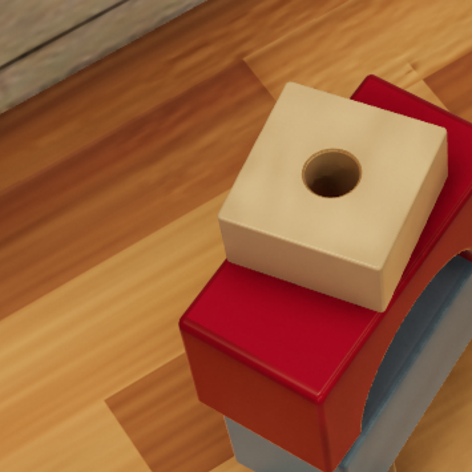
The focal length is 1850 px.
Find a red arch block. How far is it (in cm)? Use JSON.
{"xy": [290, 359], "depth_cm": 30.4}
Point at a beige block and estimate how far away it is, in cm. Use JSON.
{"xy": [311, 164], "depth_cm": 30.6}
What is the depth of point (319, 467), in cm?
32.4
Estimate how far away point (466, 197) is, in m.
0.32
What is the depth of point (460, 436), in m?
0.39
